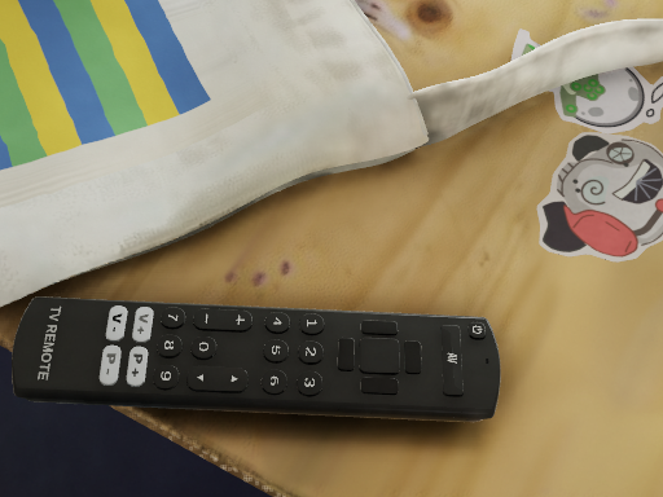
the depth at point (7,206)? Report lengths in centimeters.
That's 39.4 cm.
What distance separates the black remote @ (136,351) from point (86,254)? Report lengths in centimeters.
Estimated: 4.4 cm.
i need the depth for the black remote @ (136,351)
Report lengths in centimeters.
Roughly 36.0 cm from the viewpoint.
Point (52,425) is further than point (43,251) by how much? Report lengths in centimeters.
Close to 53.2 cm.
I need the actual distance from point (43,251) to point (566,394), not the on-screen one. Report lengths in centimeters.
The distance is about 18.4 cm.
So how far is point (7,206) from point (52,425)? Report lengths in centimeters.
It's about 55.6 cm.
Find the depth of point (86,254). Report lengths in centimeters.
Point (86,254) sits about 38.3 cm away.
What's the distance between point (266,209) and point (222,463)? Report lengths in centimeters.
approx 9.6 cm
